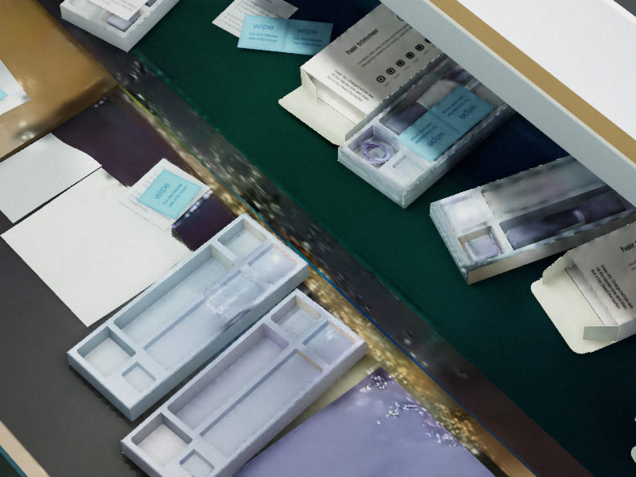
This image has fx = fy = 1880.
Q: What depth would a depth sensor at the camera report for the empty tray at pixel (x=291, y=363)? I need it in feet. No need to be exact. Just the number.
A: 6
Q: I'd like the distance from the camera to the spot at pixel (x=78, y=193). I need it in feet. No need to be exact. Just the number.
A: 7
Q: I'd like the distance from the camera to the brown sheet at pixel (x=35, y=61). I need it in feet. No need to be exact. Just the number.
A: 7
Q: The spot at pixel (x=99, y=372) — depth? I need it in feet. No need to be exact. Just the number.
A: 6
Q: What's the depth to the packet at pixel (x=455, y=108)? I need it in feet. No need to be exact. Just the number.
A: 7
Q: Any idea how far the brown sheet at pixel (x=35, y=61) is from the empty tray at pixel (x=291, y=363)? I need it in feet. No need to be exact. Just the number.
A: 2
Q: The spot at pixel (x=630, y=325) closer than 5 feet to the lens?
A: no
